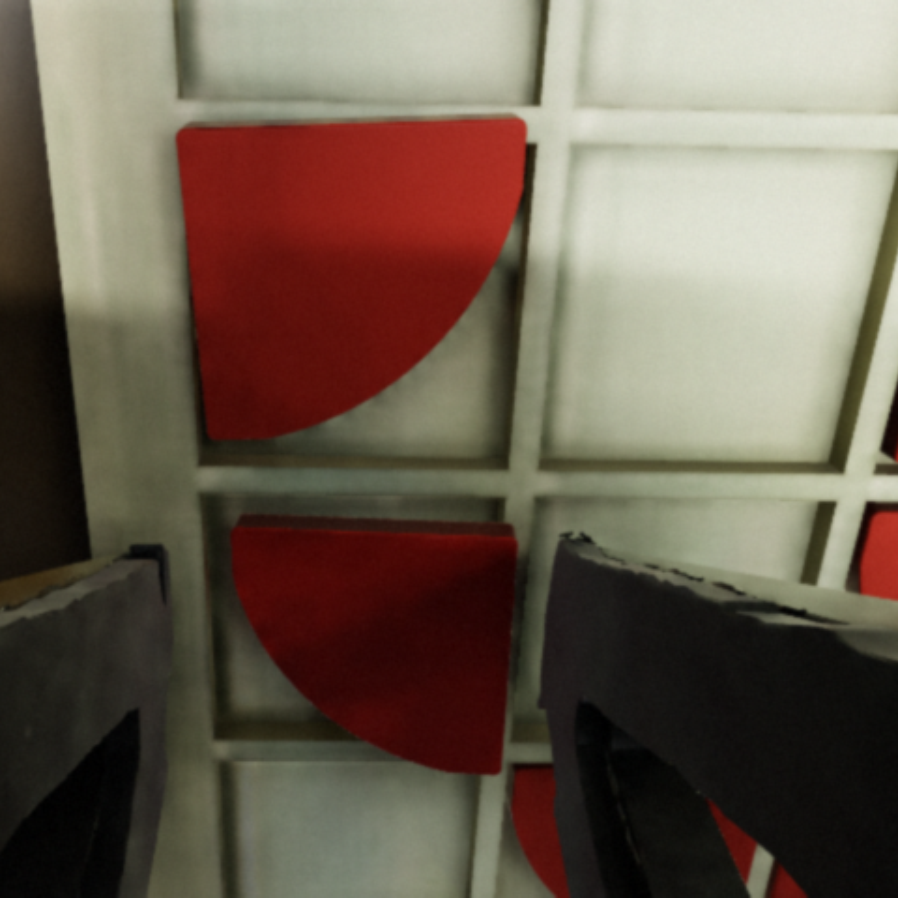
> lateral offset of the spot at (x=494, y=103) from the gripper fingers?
10mm to the right
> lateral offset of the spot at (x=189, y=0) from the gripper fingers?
12mm to the left
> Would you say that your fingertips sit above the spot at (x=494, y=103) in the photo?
No
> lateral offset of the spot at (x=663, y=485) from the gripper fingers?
27mm to the right
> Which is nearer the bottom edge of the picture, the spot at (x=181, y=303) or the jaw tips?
The jaw tips
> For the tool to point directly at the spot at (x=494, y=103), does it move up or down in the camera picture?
Up
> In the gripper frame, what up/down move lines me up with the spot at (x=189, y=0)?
46mm up
